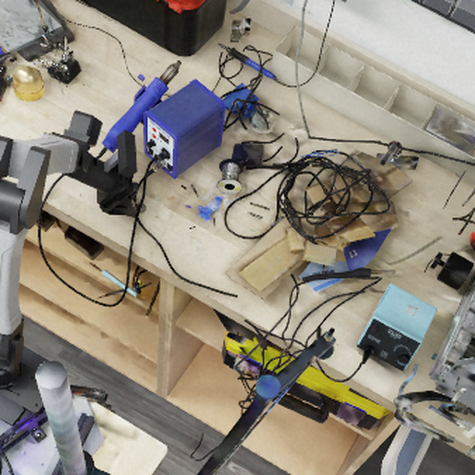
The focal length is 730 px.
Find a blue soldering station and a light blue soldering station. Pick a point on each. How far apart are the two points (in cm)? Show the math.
Blue soldering station: pixel (165, 138), depth ≈ 153.4 cm
Light blue soldering station: pixel (402, 321), depth ≈ 146.6 cm
Gap across the image ≈ 62.2 cm
Depth gap = 153.4 - 146.6 = 6.8 cm
Straight-line distance = sqrt(gap across the image^2 + depth gap^2) = sqrt(62.2^2 + 6.8^2) = 62.6 cm
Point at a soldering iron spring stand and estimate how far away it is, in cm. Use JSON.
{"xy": [65, 73], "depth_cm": 168.1}
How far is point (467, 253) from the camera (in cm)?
166.4
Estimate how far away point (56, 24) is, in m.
1.725
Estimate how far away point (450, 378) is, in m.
1.396
